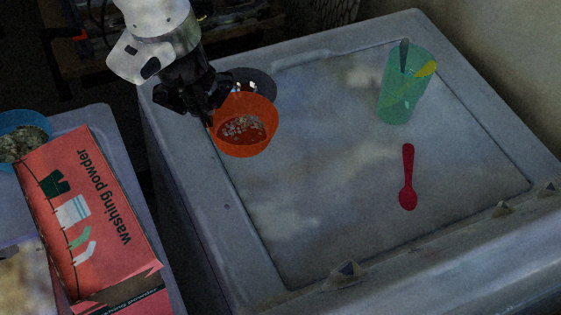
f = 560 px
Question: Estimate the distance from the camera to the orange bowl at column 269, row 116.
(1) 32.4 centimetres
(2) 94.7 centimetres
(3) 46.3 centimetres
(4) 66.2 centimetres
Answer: (2) 94.7 centimetres

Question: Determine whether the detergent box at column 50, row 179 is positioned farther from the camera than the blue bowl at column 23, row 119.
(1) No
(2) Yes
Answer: (1) No

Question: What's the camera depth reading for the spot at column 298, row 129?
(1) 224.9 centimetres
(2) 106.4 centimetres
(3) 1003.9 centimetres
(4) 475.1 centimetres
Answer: (2) 106.4 centimetres

